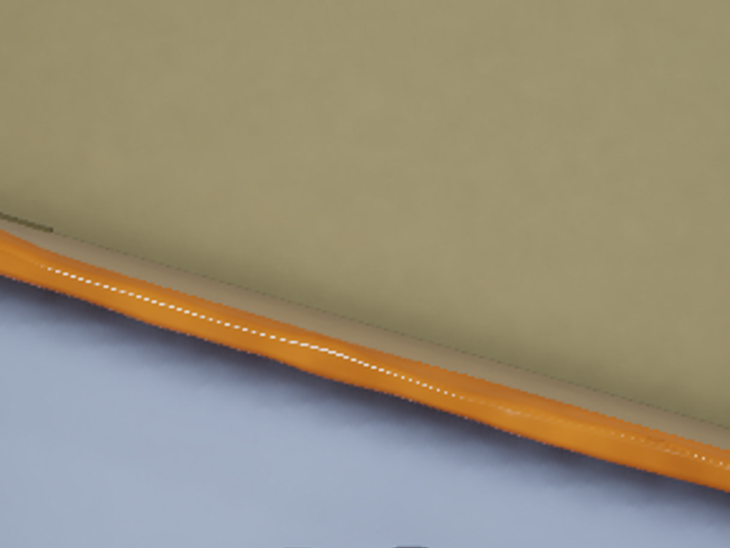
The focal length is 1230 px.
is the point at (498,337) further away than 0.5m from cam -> no
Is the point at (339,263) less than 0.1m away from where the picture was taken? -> no
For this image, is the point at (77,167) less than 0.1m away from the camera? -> no
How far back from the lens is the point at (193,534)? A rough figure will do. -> 0.24m
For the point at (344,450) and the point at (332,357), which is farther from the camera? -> the point at (344,450)
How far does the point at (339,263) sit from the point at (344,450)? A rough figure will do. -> 0.04m
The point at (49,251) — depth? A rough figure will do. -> 0.22m
